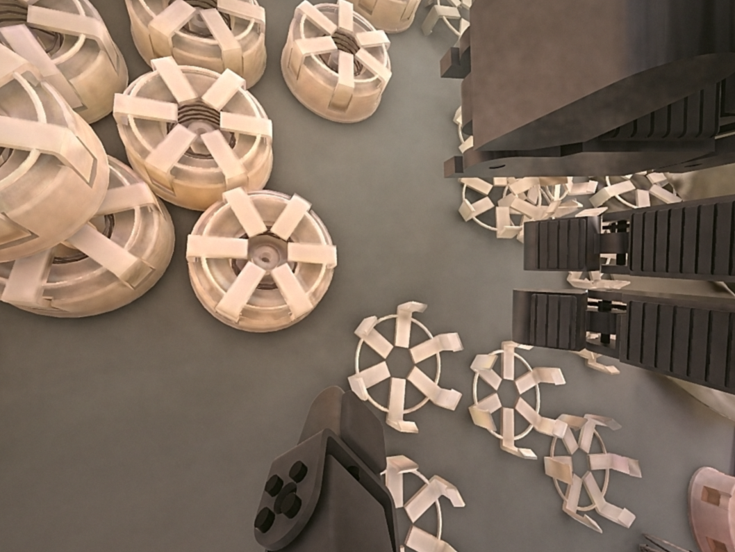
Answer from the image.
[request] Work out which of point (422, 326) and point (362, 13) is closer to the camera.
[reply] Point (422, 326)
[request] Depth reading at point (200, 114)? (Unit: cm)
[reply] 14 cm
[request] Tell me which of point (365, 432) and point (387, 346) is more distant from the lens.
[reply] Point (387, 346)
